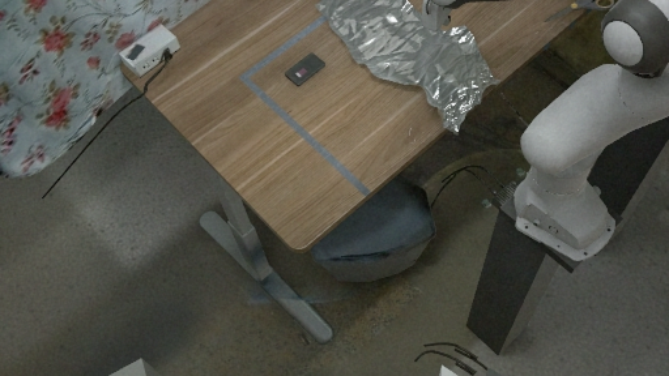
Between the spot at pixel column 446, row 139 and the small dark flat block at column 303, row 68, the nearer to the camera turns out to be the small dark flat block at column 303, row 68.
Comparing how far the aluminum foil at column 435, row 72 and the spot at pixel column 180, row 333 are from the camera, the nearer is the aluminum foil at column 435, row 72.
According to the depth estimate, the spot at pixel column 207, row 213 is 2.63 m from the camera.
